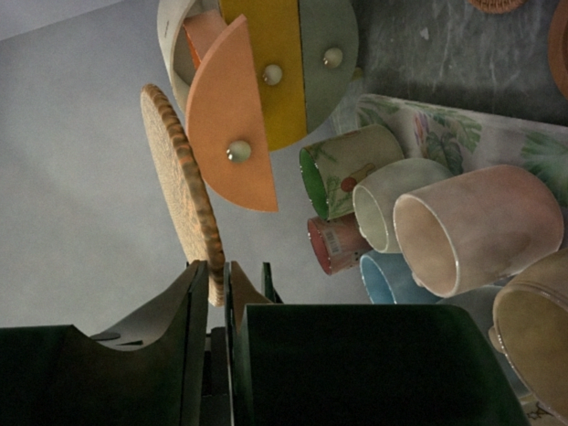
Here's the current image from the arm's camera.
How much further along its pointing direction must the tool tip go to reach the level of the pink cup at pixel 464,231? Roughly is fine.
8 cm
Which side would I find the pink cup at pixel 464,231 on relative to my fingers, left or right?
right
